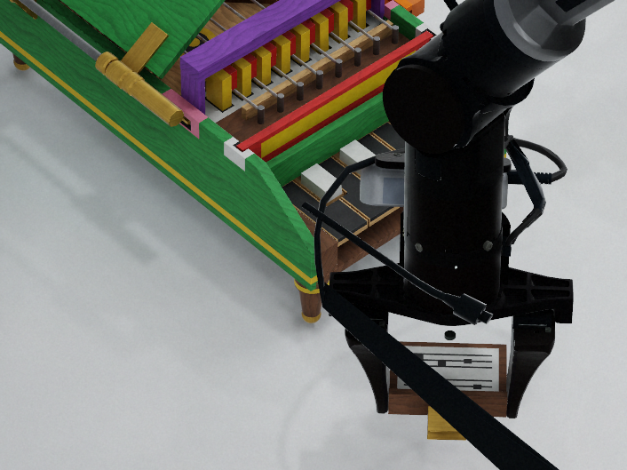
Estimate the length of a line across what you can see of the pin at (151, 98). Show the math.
Actual span ≈ 4.0 cm
Edges: (133, 84), (180, 121)
Span in the image = √((180 − 133)² + (121 − 84)²) = 60 px
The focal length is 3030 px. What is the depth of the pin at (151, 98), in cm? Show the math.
Distance from the camera = focal length × actual span / span in the image = 3030 × 4.0 / 60 = 202.0 cm
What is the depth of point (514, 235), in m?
1.77
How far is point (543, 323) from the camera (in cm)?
180.4
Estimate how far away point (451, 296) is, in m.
1.67
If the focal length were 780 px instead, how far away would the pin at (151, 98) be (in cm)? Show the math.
Distance from the camera = focal length × actual span / span in the image = 780 × 4.0 / 60 = 52.0 cm
